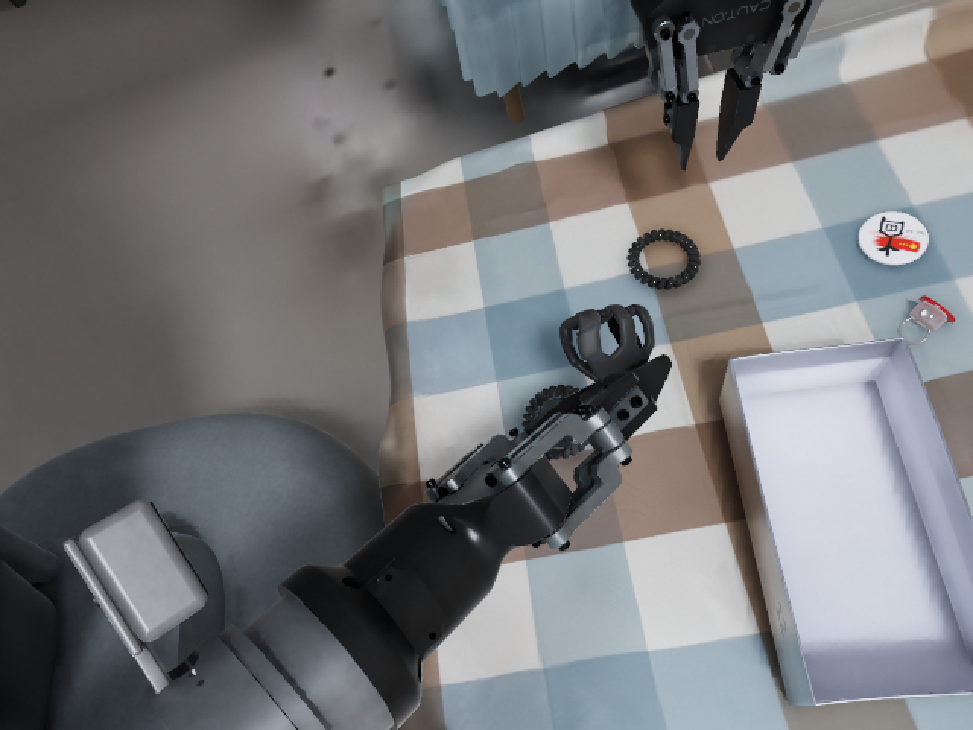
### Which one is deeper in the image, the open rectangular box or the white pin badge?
The white pin badge

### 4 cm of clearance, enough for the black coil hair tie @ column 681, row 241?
No

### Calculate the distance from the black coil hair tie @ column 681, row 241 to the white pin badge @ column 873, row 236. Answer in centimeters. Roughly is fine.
13 cm

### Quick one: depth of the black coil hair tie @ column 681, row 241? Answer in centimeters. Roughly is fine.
51 cm

